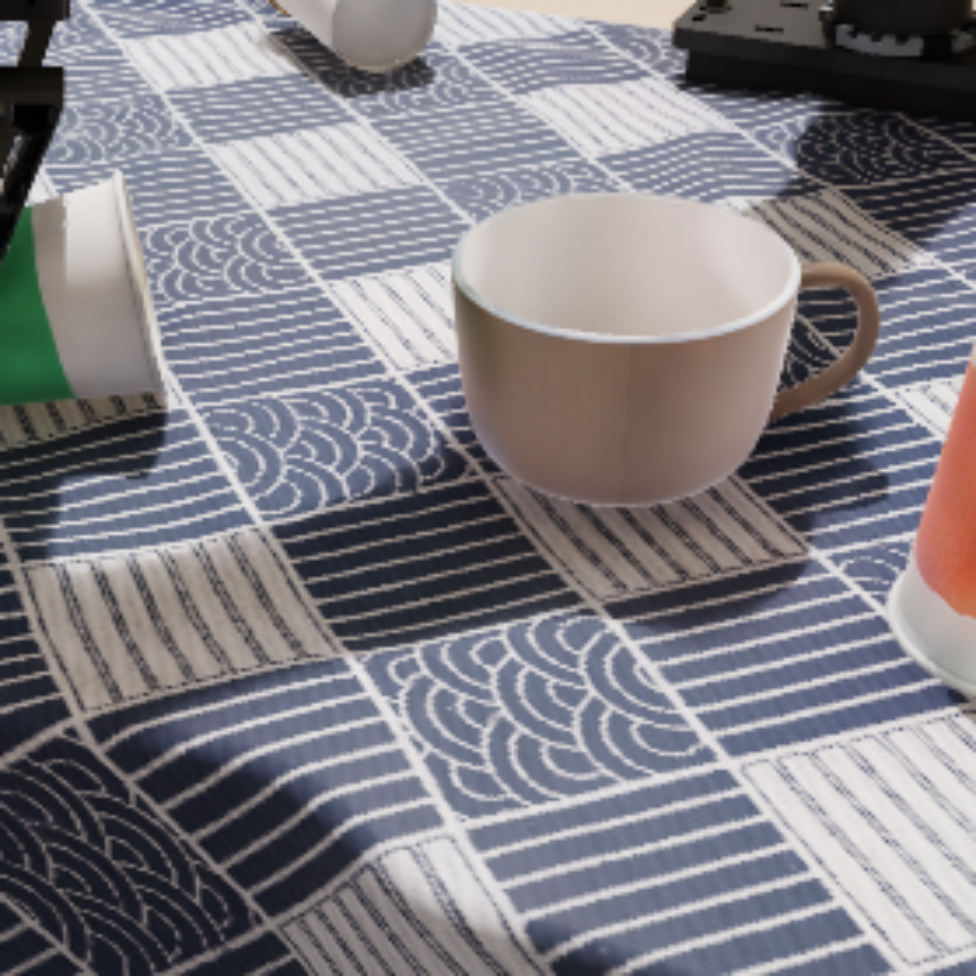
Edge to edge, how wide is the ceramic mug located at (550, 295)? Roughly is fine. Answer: 13 cm
